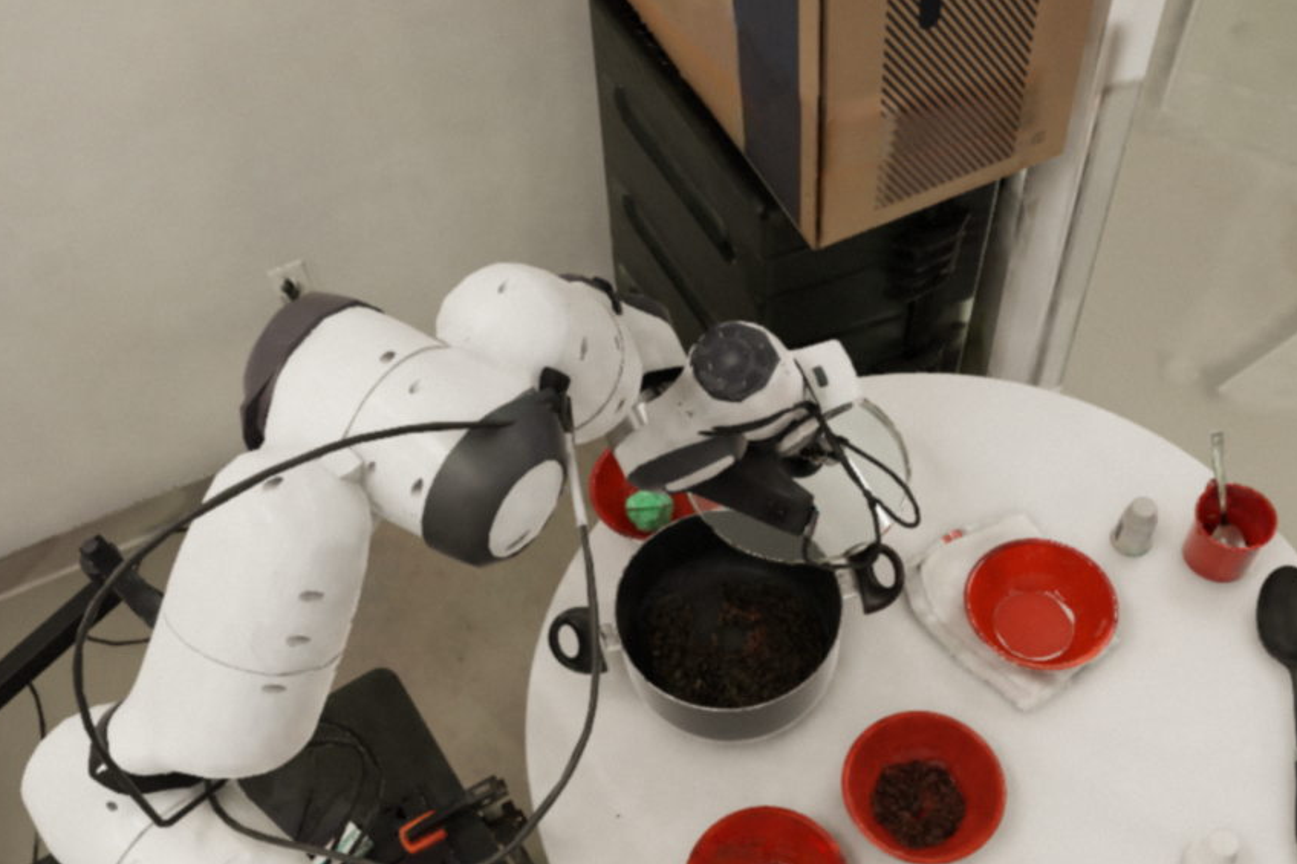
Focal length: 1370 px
Operator: The red bowl at column 1027, row 623 is how far from the camera? Reply in plain English.
Robot: The camera is 1.53 m from the red bowl at column 1027, row 623.
Operator: The black pot at column 666, row 571 is how far from the camera? Reply in plain English.
Robot: The camera is 1.57 m from the black pot at column 666, row 571.
Operator: Edge to edge, how wide is the red bowl at column 1027, row 623? Reply in plain English.
Robot: Approximately 0.16 m.
Operator: The red bowl at column 1027, row 623 from the black pot at column 666, row 571, distance? Reply in plain English.
Robot: Somewhere around 0.41 m.
